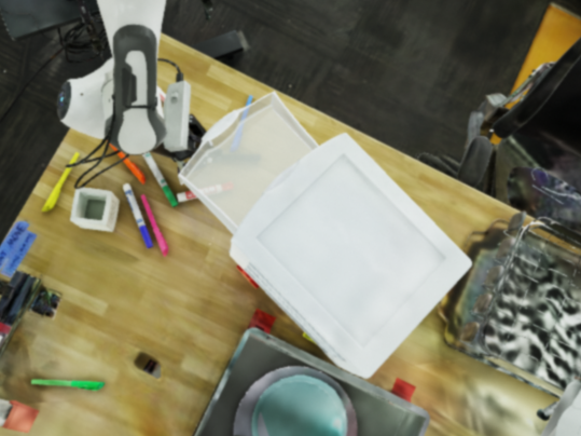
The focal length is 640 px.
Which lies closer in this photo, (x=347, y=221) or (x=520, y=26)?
(x=347, y=221)

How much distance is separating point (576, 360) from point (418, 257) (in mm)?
540

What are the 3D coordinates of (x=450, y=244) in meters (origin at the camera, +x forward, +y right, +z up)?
(1.096, 0.274, -0.045)

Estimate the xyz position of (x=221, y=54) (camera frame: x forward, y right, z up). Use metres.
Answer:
(2.135, -0.230, 0.544)

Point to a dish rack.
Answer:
(470,336)

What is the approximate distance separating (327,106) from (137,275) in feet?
3.661

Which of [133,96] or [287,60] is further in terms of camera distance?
[287,60]

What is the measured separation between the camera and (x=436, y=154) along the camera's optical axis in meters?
2.242

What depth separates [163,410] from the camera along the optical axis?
4.267 ft

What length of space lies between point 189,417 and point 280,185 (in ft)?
1.755

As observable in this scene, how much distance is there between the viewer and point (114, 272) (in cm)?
132.9

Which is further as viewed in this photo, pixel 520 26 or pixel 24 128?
pixel 520 26

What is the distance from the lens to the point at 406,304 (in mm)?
1073

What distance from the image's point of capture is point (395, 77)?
7.444ft

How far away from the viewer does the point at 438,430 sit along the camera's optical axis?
4.435 ft

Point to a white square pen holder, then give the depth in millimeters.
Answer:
[93, 206], 1334 millimeters

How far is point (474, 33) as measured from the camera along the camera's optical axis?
7.639 ft

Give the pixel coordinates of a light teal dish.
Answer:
(281,410)

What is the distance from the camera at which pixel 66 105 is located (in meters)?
1.105

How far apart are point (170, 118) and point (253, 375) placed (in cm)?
54.0
